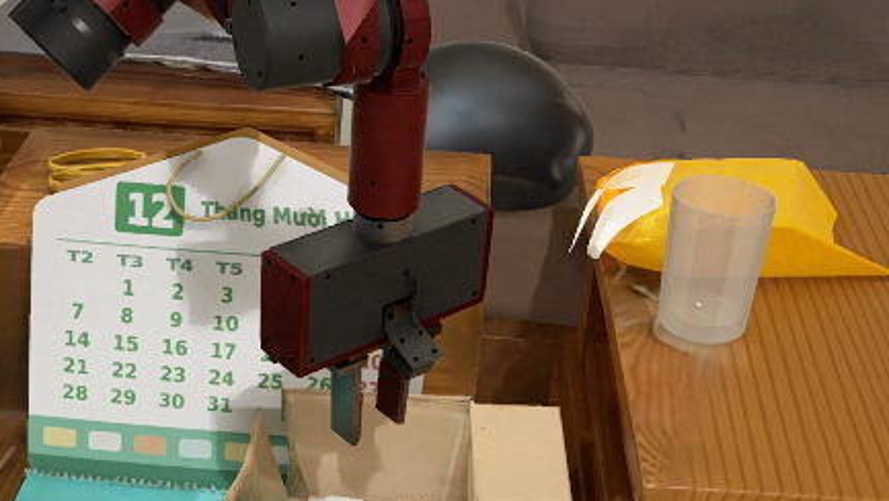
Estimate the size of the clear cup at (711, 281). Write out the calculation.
Real size ≈ 13.2 cm
Edges: (703, 344), (727, 176)
Size in pixels = √((727 − 703)² + (344 − 176)²) = 170 px
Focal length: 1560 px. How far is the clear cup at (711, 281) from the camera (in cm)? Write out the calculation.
Distance from the camera = focal length × real size / size in pixels = 1560 × 13.2 / 170 = 121.1 cm
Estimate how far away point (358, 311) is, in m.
0.98
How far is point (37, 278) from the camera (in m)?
1.29
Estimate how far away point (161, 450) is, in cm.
127.8
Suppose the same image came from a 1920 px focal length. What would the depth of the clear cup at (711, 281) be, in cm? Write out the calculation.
Distance from the camera = focal length × real size / size in pixels = 1920 × 13.2 / 170 = 149.1 cm
